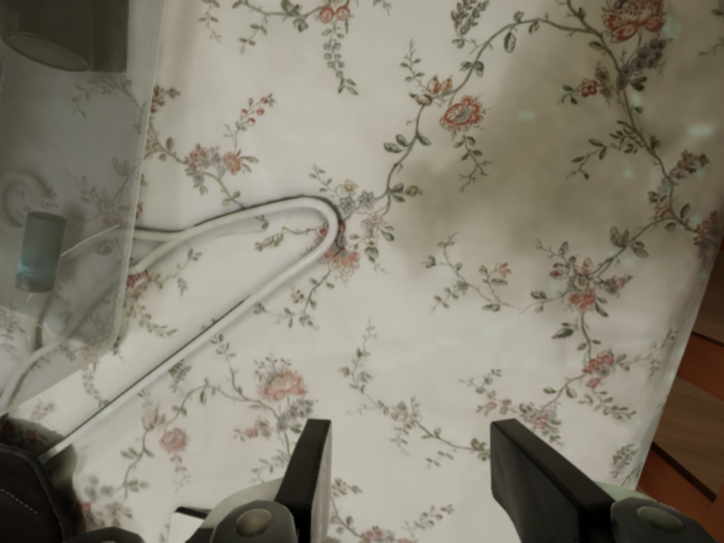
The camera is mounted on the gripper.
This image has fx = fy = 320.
**How far does point (205, 218) lie from the point of view of this shot? A rough figure will do.**
~10 in.

**In three-dimensional space, how far apart are point (695, 152) and the white clothes hanger near (222, 220)? A rough figure will do.**
~12 in.

**Could you estimate how far the white clothes hanger near (222, 220) is from the camera? A rough figure will do.**
~9 in.

